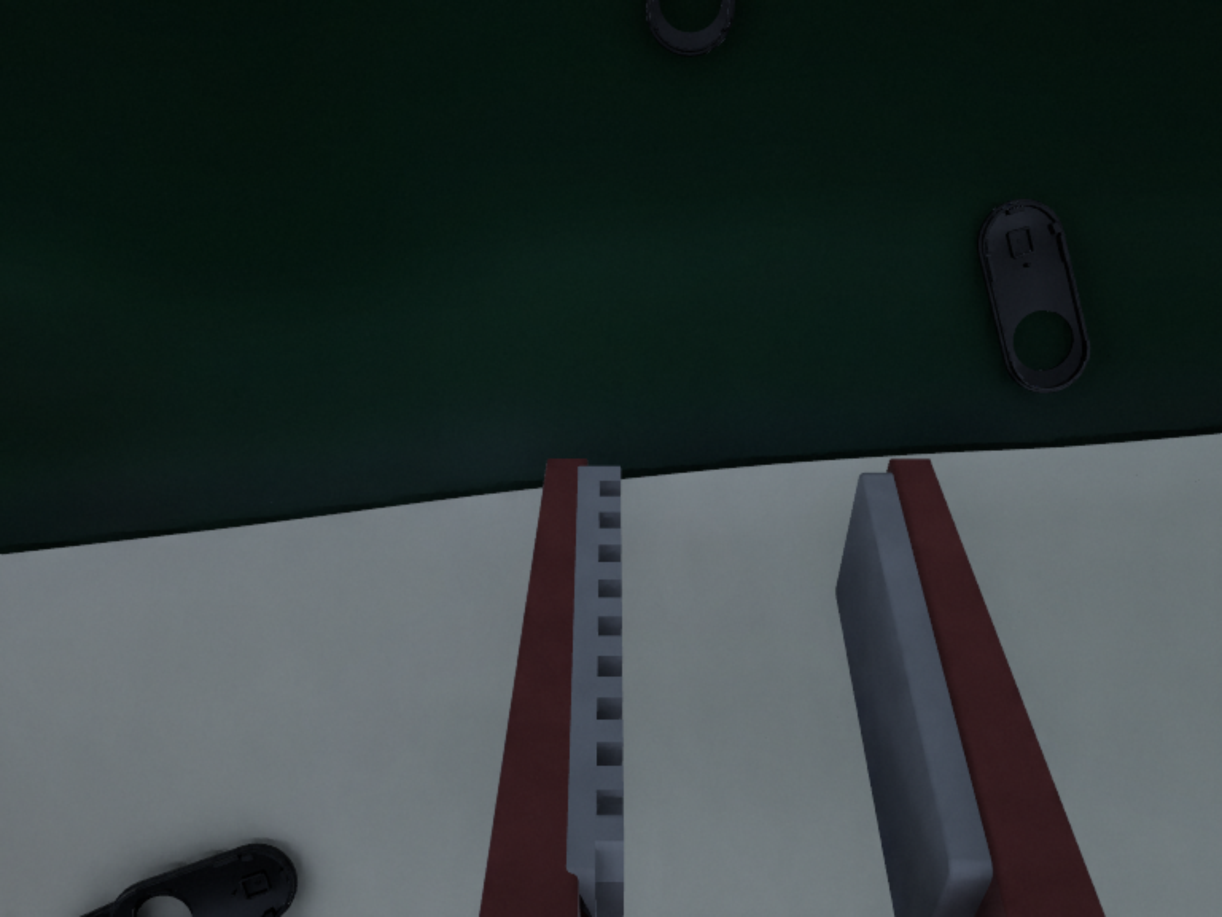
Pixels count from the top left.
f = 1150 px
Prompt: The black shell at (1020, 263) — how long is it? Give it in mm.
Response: 32

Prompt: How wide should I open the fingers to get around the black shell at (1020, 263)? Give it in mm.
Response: 14

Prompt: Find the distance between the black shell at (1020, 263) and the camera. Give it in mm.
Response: 191

